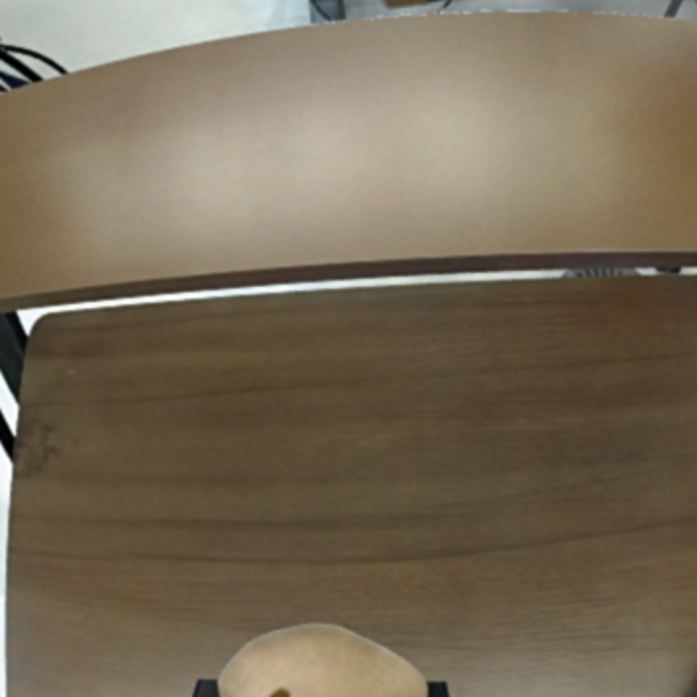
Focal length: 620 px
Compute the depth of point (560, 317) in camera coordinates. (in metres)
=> 0.354
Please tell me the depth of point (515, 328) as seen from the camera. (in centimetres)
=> 35.6
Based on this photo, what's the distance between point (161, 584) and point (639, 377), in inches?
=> 12.0
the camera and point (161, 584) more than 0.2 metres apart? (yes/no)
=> Yes.
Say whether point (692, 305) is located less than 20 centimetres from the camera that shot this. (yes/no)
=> No.
